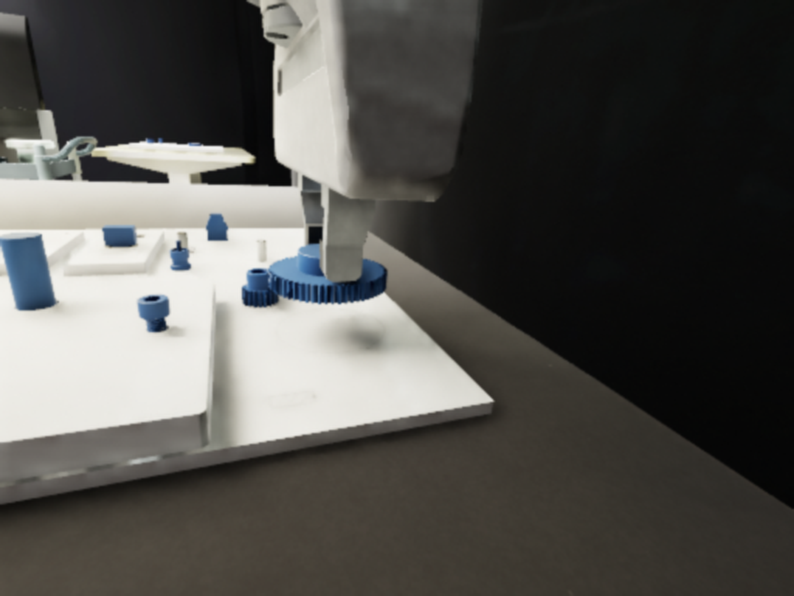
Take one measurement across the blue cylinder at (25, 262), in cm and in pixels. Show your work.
Physical size ~ 3.7 cm
Edges: (19, 233), (36, 310)
Size in pixels = sqrt((36 - 19)**2 + (310 - 233)**2) = 79 px
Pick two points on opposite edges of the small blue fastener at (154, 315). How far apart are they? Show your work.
Physical size ~ 1.7 cm
Edges: (152, 295), (156, 332)
Size in pixels = sqrt((156 - 152)**2 + (332 - 295)**2) = 37 px
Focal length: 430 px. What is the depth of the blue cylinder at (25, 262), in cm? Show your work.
Distance = focal length * physical size / size in pixels = 430 * 3.7 / 79 = 20.1 cm
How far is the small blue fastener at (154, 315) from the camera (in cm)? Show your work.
Distance = focal length * physical size / size in pixels = 430 * 1.7 / 37 = 19.8 cm
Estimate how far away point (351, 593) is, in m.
0.109
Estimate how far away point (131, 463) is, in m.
0.137
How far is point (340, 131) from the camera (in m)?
0.118
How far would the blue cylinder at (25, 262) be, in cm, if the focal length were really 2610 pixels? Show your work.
Distance = focal length * physical size / size in pixels = 2610 * 3.7 / 79 = 122.2 cm
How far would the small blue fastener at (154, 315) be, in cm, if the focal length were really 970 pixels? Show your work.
Distance = focal length * physical size / size in pixels = 970 * 1.7 / 37 = 44.6 cm
